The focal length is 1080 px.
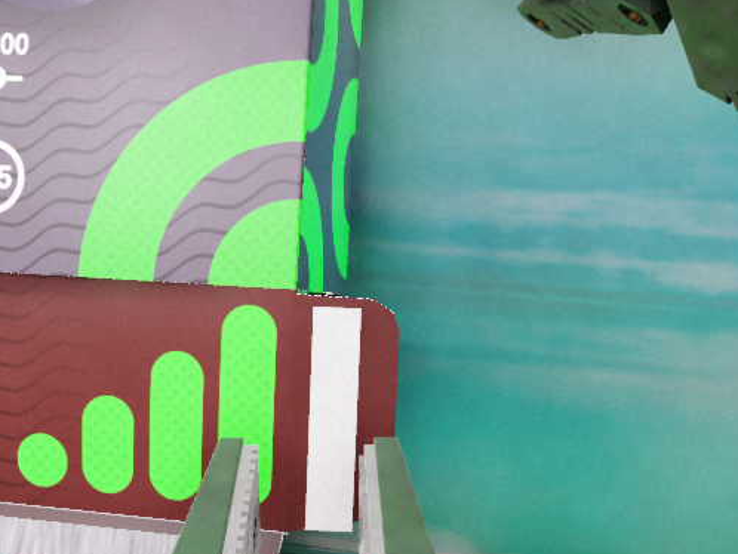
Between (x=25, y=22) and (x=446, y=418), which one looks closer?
(x=25, y=22)

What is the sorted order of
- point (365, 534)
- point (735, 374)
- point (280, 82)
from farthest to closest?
point (735, 374) > point (280, 82) > point (365, 534)

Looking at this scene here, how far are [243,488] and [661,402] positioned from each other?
12.4cm

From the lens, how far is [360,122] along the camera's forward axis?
28.6 cm

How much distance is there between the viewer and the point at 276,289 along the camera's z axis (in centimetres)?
23.2

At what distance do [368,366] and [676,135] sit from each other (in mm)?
102

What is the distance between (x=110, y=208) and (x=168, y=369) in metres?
0.038

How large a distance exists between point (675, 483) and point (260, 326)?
0.113 meters

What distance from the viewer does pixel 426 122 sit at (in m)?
0.283

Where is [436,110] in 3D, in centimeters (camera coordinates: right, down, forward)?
(1.7, -4.3, 28.3)

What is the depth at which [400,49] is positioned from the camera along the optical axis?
28.5 centimetres

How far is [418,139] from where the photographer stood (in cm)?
28.3

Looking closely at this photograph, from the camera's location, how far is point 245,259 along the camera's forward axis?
0.232 m

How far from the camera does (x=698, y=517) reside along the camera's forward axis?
26.8 cm

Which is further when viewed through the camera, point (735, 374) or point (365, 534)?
point (735, 374)

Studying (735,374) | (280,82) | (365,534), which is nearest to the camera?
(365,534)

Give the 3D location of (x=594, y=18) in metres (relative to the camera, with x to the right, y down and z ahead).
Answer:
(0.039, -0.045, 0.191)

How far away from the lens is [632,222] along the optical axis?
10.76 inches

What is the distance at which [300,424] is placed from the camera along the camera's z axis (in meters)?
0.233

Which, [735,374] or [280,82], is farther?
[735,374]

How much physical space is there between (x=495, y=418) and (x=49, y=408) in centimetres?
11.1

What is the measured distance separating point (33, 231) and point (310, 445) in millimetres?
78

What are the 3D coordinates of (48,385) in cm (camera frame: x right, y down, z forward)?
(-7.3, 2.5, 24.1)
